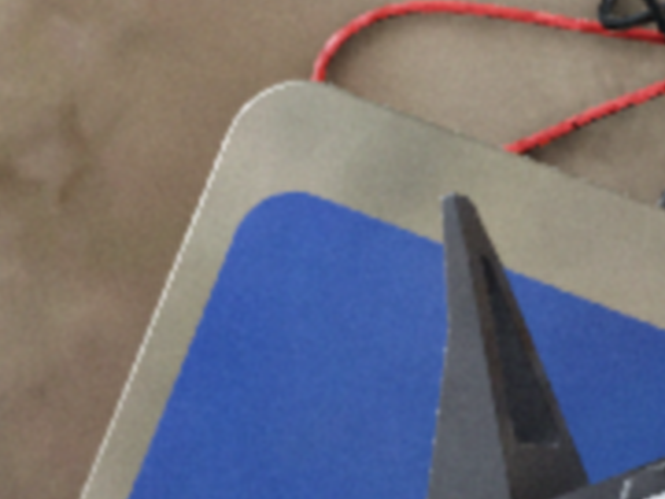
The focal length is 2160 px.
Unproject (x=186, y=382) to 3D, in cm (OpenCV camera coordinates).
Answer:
(-5.8, 5.3, 87.1)

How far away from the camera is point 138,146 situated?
1062mm

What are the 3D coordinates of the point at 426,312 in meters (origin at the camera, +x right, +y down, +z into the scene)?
(0.037, 0.025, 0.851)

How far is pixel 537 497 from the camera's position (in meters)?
0.46

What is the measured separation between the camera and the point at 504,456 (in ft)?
1.47

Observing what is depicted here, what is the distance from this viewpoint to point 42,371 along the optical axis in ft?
3.48

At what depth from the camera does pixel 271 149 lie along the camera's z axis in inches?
34.44

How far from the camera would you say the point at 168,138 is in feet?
3.47

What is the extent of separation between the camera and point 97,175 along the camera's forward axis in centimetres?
106.5

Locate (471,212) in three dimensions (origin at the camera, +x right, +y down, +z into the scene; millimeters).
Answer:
(32, -8, 492)

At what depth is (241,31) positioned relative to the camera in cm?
105.6

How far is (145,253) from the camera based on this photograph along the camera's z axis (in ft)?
3.46
